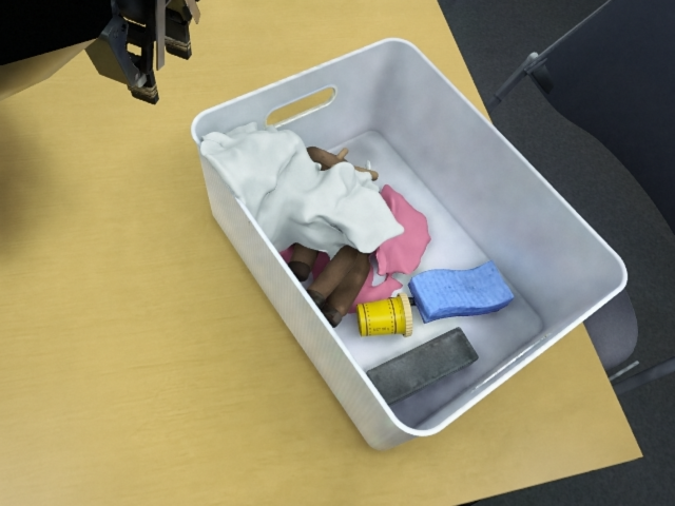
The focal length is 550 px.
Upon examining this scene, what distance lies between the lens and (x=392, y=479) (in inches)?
22.42

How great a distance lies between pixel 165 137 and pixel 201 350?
0.998 feet

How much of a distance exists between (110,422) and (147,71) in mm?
353

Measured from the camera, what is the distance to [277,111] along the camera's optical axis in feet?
2.574

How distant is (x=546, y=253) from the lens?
2.034ft

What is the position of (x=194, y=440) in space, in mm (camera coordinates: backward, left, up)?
(-562, 146, -192)

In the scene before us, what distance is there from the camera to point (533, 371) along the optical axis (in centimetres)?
64.7

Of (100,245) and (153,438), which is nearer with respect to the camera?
(153,438)

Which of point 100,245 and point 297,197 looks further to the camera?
point 100,245

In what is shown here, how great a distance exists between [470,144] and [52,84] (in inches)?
22.38

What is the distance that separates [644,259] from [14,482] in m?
2.038

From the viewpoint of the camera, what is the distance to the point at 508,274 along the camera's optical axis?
0.687m

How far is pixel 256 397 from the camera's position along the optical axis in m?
0.590

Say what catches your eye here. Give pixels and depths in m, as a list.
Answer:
- white towel [287,199]: 0.570 m
- yellow can [383,315]: 0.607 m
- dark grey block [430,353]: 0.605 m
- blue sponge [428,288]: 0.653 m

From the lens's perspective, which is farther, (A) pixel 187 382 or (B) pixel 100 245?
(B) pixel 100 245

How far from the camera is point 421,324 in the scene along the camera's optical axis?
2.140ft

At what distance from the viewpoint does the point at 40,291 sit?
614mm

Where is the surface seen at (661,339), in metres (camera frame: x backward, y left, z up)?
(-1.826, -1.079, -0.289)
